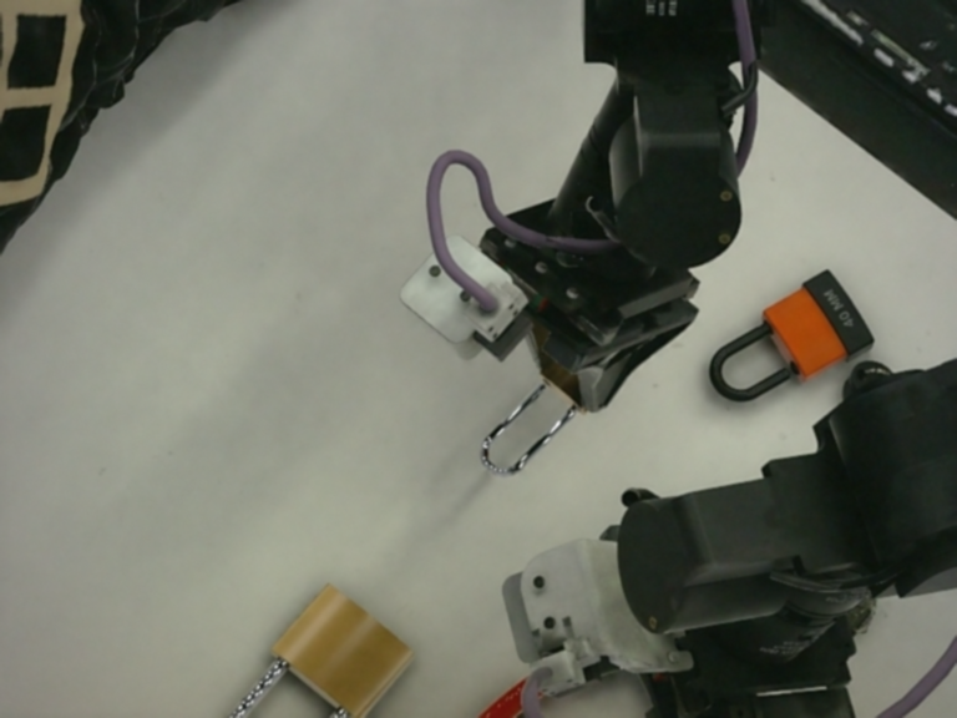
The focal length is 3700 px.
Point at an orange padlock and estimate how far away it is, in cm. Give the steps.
Location: (833, 327)
Opposite edges: (762, 310), (806, 382)
Size in pixels = √((806 − 762)² + (382 − 310)²) = 84 px
True size ≈ 4.3 cm
Depth = focal length × true size / size in pixels = 3700 × 4.3 / 84 = 189.4 cm
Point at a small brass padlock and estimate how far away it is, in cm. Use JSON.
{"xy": [552, 375], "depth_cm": 184.5}
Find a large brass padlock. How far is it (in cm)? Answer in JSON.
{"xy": [358, 647], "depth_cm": 185.2}
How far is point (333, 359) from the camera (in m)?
1.920
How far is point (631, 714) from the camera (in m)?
1.859
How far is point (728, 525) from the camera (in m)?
1.531
